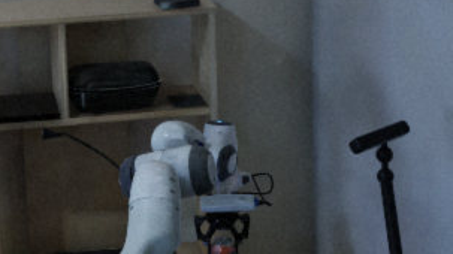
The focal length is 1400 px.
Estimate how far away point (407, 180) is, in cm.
334.9
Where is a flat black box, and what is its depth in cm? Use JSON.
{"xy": [8, 109], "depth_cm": 372.6}
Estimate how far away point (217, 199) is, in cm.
347.5
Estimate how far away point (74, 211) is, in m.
3.98
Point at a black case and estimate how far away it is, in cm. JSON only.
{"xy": [114, 88], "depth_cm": 368.1}
